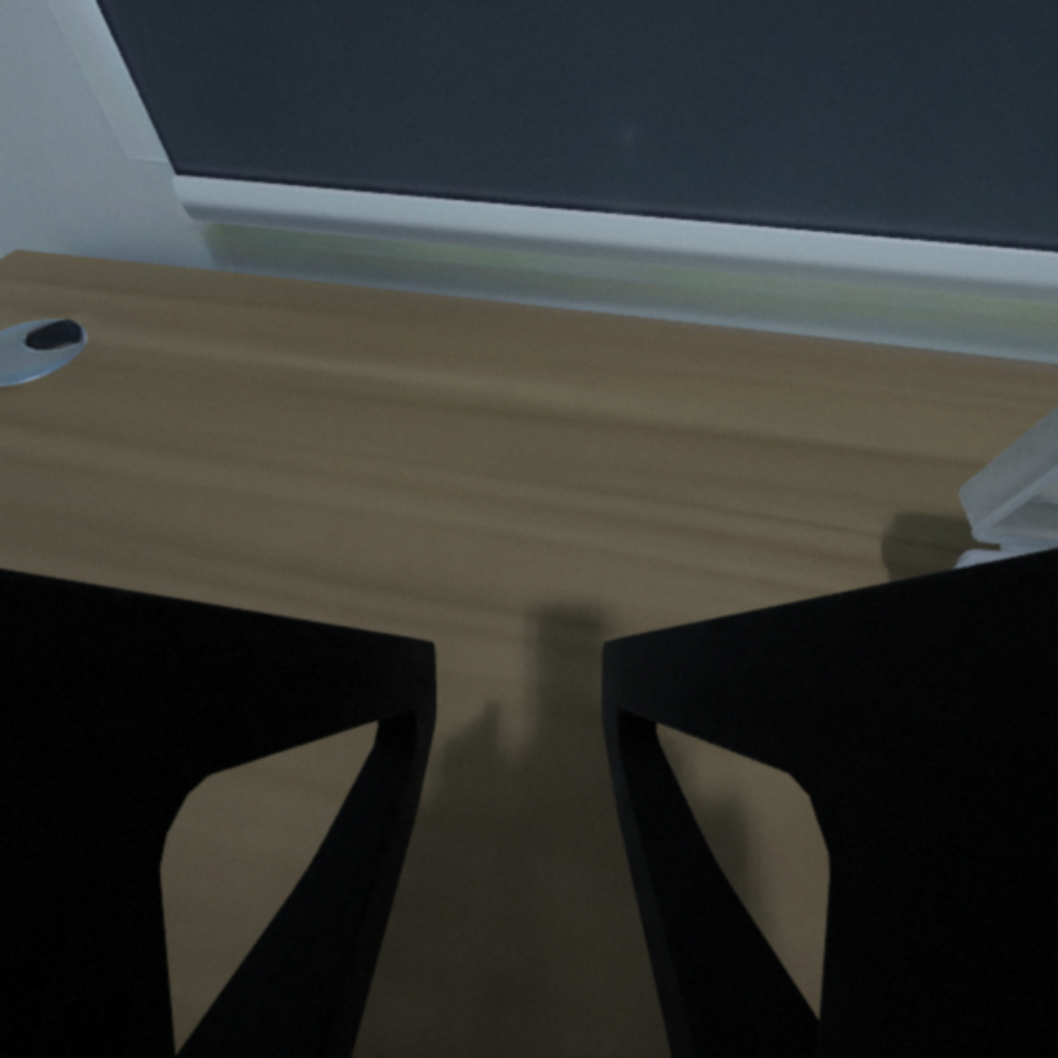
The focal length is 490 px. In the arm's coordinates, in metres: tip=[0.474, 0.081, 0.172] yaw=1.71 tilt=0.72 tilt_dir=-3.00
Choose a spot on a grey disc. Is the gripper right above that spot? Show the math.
Grey disc: pixel (30, 343)
Going straight down, the gripper lands at: (523, 768)
Offset right in the image ≈ -0.289 m
Offset up in the image ≈ 0.223 m
Image right, in the arm's axes = (cos(yaw), sin(yaw)) = (cos(1.71), sin(1.71)) = (-0.139, 0.990)
Image up, in the arm's axes = (-sin(yaw), cos(yaw)) = (-0.990, -0.139)
Move = offset right × image right + offset up × image up = -0.289 × (-0.139, 0.990) + 0.223 × (-0.990, -0.139) = (-0.181, -0.317) m
New position = tip + move = (0.474, 0.081) + (-0.181, -0.317) = (0.293, -0.236) m
Length of the move = √((-0.181)² + (-0.317)²) = 0.365 m
Lined up (within 0.02 m)? 0.365 ≥ 0.02, so no
